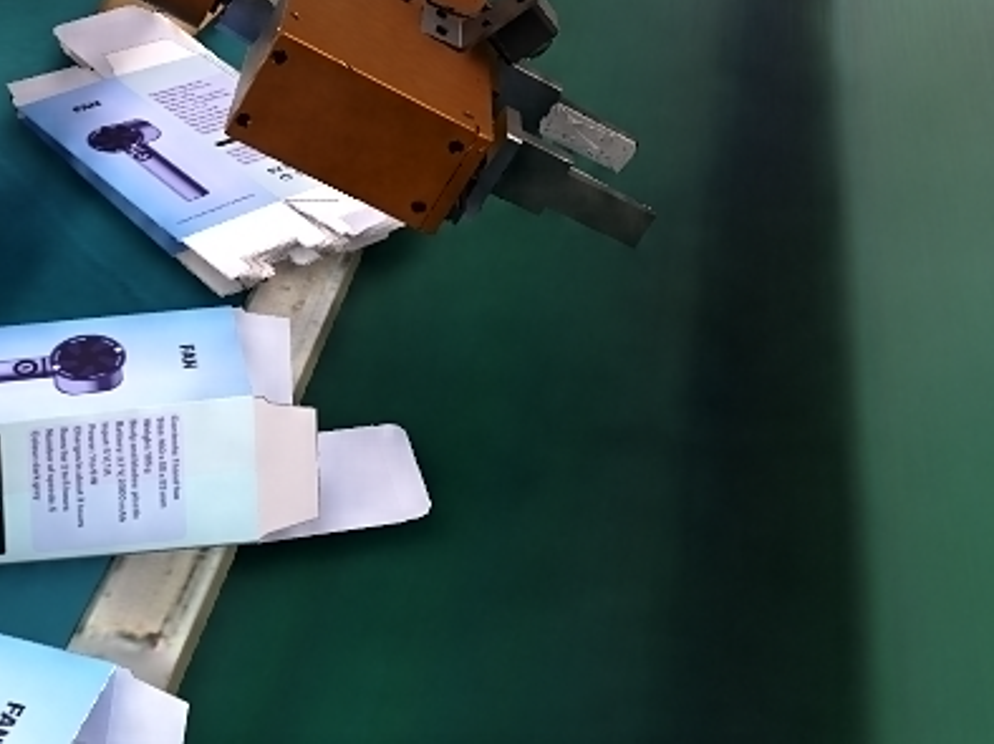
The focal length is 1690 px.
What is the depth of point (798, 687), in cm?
61.4
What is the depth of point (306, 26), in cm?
57.9
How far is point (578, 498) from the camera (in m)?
0.69
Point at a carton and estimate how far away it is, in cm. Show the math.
Location: (230, 462)
Edge pixels: (102, 318), (123, 554)
Size in pixels = √((123 - 102)² + (554 - 318)²) = 237 px
Physical size ≈ 9.3 cm
Depth = focal length · physical size / size in pixels = 1690 · 9.3 / 237 = 66.3 cm
